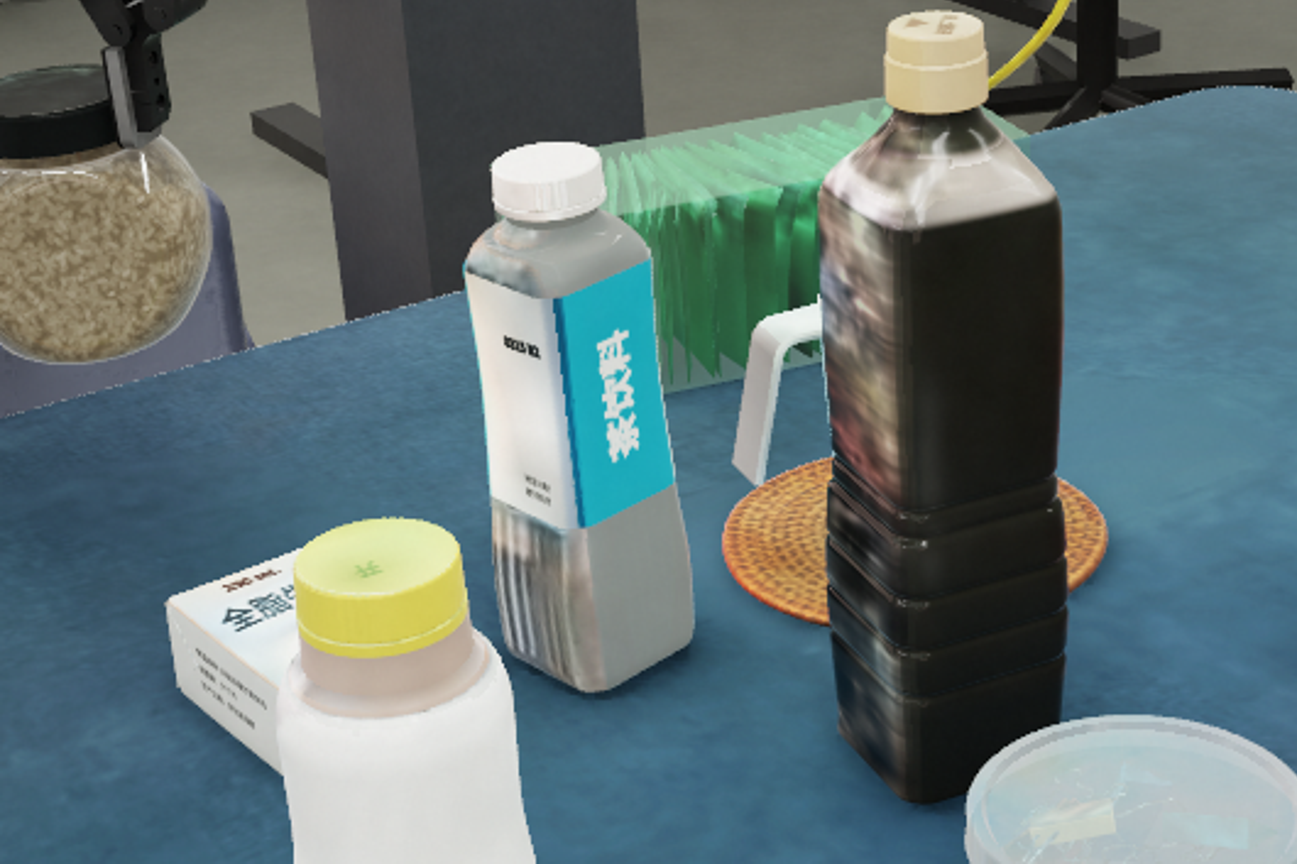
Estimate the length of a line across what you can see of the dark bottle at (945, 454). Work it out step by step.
Actual size ≈ 7.8 cm
Edges: (832, 457), (1057, 453)
Size in the image = √((1057 − 832)² + (457 − 453)²) = 225 px
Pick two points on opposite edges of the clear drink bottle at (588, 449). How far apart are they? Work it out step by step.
Actual size ≈ 6.7 cm
Edges: (487, 460), (670, 441)
Size in the image = √((670 − 487)² + (460 − 441)²) = 184 px
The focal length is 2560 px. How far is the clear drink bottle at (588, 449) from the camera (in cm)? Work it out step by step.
Depth = focal length × actual size ÷ size in the image = 2560 × 6.7 ÷ 184 = 93.2 cm
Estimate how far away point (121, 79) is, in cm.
89.6
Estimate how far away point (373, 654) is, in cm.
58.3
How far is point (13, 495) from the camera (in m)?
1.125
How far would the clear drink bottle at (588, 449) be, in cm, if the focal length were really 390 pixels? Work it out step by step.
Depth = focal length × actual size ÷ size in the image = 390 × 6.7 ÷ 184 = 14.2 cm
